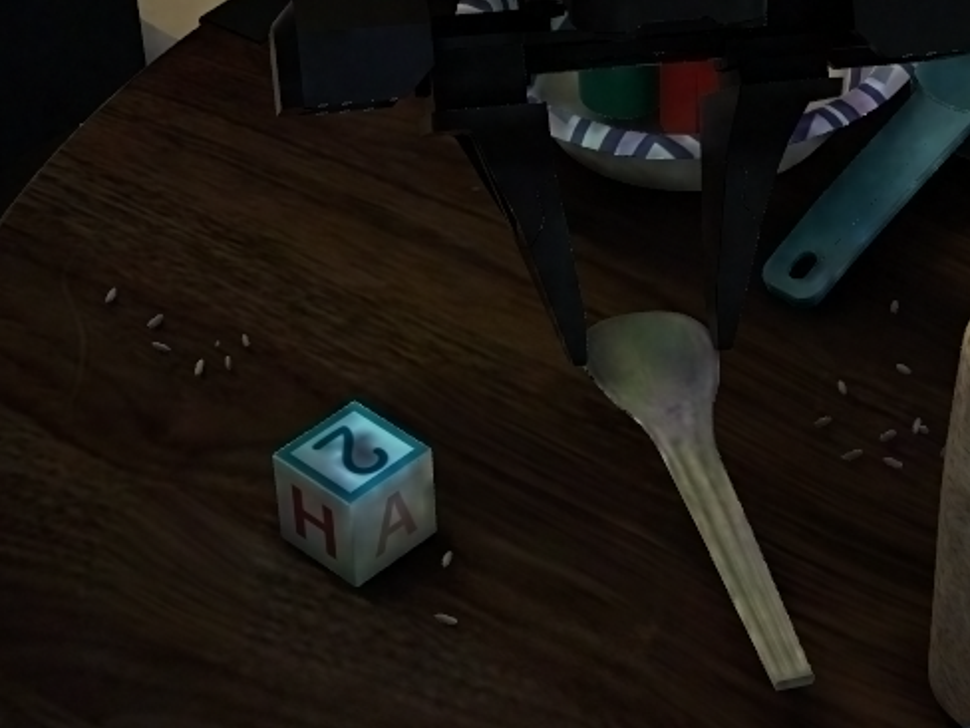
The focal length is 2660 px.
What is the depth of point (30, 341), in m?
0.776
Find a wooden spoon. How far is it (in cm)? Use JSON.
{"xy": [633, 368], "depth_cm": 71.5}
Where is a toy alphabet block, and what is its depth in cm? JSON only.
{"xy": [324, 478], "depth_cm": 68.9}
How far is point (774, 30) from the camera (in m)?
0.711
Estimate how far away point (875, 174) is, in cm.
81.9
